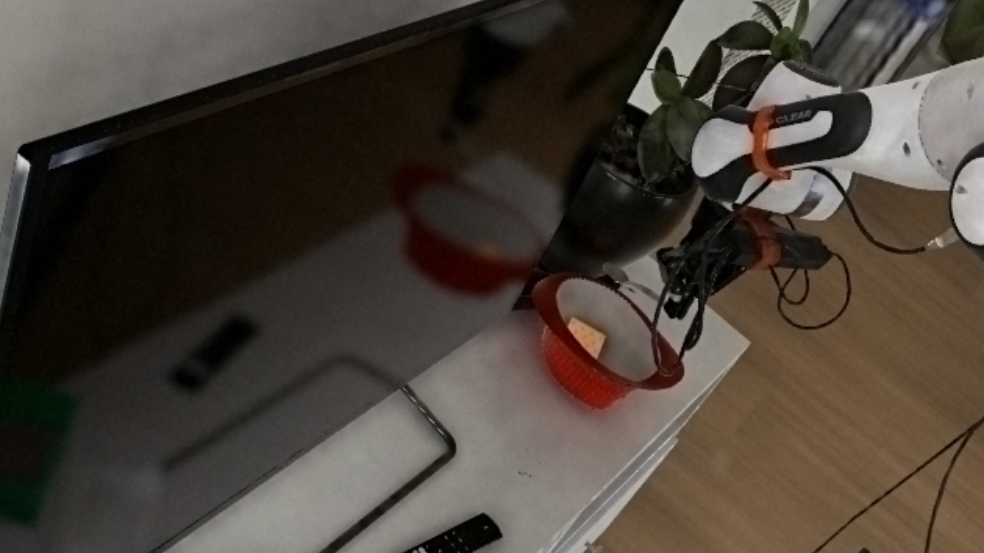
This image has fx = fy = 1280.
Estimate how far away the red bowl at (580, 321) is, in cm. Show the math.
Actual span ≈ 20.1 cm
Opposite edges: (546, 278), (633, 390)
Span in pixels = sqrt((633 - 546)^2 + (390 - 278)^2) = 142 px
Depth = focal length * actual span / span in pixels = 1280 * 20.1 / 142 = 181.2 cm
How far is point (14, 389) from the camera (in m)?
0.819
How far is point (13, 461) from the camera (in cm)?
88.1
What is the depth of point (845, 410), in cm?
323.6
